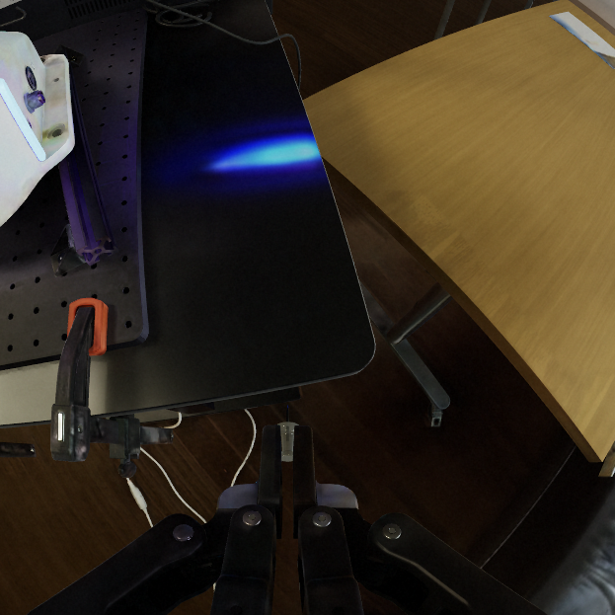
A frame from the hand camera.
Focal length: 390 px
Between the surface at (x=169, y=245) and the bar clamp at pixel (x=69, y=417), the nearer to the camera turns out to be the bar clamp at pixel (x=69, y=417).
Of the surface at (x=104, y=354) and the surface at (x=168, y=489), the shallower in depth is the surface at (x=104, y=354).
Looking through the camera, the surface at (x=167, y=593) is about 0.089 m away.
